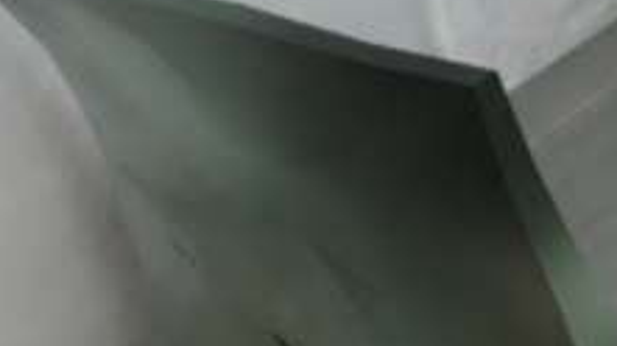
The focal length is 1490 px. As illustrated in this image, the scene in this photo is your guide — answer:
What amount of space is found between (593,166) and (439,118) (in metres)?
0.160

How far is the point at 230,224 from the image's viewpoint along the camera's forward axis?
8.06 inches

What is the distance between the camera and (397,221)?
0.161m

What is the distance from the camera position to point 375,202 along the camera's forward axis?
163 mm

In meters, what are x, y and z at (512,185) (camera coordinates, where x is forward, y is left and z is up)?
(0.139, -0.019, -0.001)

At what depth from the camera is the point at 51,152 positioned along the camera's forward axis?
25.0 cm

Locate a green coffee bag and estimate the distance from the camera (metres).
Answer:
(375, 199), 0.162 metres

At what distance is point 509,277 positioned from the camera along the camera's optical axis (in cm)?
15.0

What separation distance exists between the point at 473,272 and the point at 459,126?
0.071 ft

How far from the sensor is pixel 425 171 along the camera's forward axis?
5.84 inches

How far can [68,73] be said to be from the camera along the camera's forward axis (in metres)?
0.221

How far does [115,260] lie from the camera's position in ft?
0.865

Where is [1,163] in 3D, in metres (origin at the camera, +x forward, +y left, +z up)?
(0.245, 0.051, 0.002)

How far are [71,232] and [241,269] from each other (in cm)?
5.8
